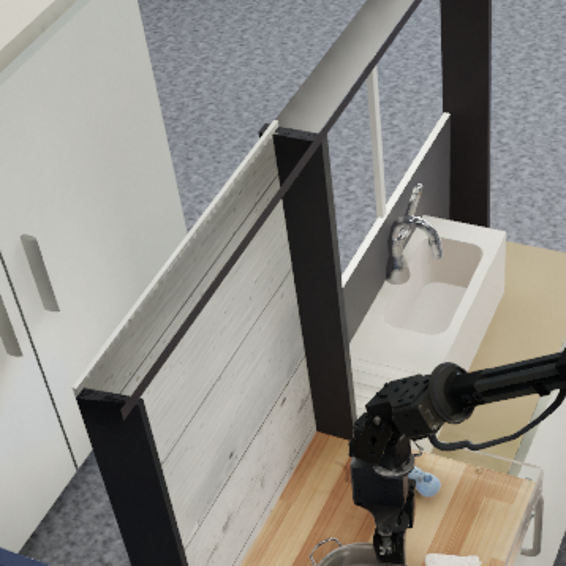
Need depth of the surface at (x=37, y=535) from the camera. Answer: Approximately 1.92 meters
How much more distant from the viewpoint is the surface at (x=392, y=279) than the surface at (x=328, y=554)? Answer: Approximately 0.29 meters
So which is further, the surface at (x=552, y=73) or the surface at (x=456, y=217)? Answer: The surface at (x=552, y=73)
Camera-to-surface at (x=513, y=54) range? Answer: Approximately 2.82 meters
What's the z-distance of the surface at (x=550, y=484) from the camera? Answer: Approximately 1.55 meters
